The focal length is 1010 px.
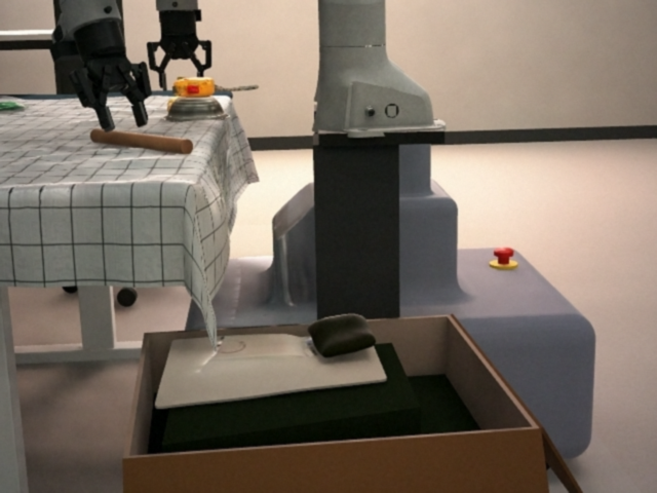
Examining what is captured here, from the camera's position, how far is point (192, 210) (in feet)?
4.239

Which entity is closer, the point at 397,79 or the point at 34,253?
the point at 34,253

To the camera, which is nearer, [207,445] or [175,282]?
[207,445]

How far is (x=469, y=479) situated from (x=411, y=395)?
0.483 ft

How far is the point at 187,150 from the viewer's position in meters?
1.552

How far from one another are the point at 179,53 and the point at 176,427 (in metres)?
1.242

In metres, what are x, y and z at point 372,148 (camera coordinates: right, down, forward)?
(0.071, -0.159, 1.649)

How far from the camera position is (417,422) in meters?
1.137

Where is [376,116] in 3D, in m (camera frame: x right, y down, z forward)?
(0.077, -0.210, 1.645)

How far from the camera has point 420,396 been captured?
138.5 centimetres

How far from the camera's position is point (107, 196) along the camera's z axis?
1.286 metres

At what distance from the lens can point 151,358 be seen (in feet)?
4.630

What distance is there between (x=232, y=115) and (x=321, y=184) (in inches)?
34.41

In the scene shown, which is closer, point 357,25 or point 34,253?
point 34,253

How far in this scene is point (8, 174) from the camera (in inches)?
56.27

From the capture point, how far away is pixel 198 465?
1.023 m

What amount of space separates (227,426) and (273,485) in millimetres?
98
